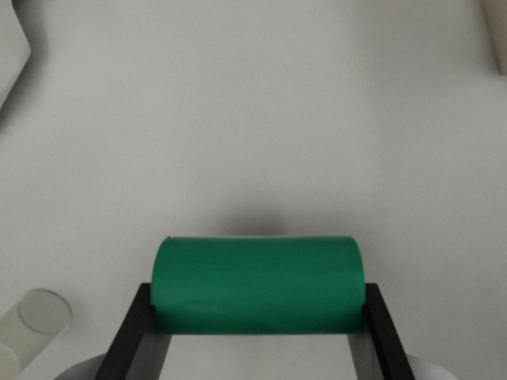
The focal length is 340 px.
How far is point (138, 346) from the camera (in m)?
0.08
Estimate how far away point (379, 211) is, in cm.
14.3
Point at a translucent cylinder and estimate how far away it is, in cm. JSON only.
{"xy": [9, 348], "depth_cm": 12.5}
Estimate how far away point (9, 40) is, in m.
0.12
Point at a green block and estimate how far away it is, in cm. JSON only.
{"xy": [229, 267], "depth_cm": 9.5}
